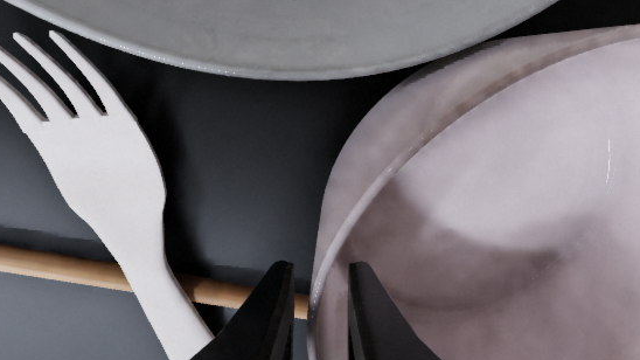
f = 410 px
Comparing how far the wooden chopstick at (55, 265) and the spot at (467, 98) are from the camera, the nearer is the spot at (467, 98).
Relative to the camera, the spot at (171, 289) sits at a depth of 116 mm.
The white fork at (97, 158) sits 100 mm from the camera.
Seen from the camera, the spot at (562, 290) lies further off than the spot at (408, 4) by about 49 mm.
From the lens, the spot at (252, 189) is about 118 mm away.
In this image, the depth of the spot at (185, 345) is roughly 132 mm.
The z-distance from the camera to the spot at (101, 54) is 94 mm.
